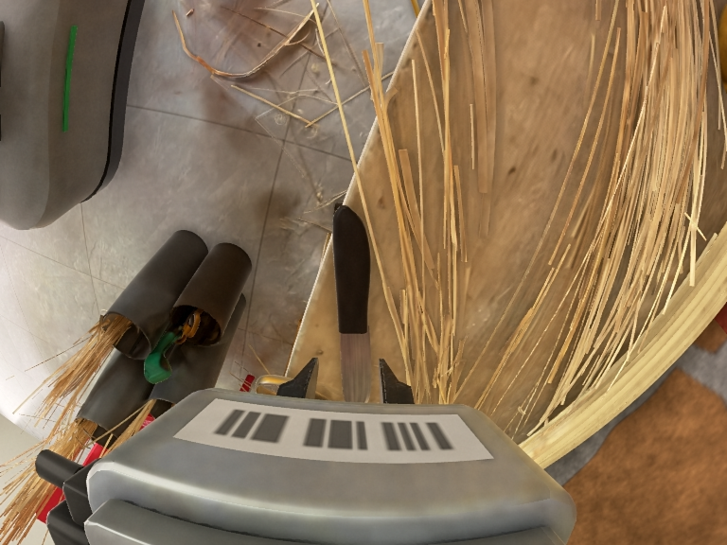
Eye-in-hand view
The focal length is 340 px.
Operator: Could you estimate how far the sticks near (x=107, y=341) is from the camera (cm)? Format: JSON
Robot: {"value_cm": 46.3}
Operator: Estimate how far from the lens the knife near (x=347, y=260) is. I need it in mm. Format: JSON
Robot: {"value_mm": 207}
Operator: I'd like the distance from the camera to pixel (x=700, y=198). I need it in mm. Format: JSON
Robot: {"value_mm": 159}
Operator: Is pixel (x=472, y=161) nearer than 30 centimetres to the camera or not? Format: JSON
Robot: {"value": true}
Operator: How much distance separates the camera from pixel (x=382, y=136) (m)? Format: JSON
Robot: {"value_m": 0.178}
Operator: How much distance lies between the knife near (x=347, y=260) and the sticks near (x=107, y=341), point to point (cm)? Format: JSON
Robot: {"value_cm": 51.4}
